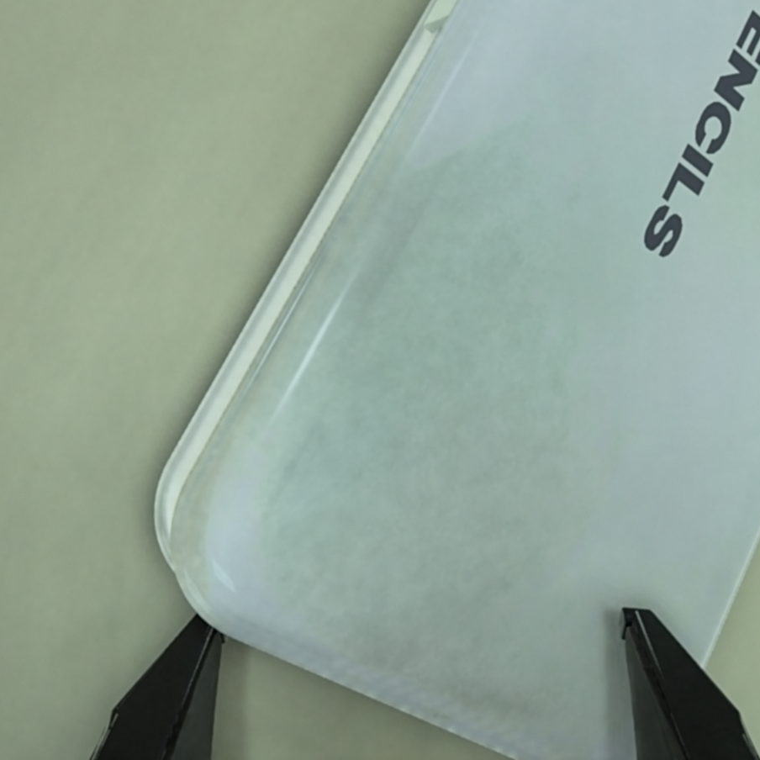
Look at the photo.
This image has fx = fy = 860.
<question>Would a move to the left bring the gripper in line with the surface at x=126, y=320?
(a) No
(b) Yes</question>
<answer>(b) Yes</answer>
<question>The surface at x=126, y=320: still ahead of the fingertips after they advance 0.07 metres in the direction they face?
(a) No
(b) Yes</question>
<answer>(a) No</answer>
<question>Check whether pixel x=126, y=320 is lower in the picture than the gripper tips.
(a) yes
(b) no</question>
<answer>(b) no</answer>
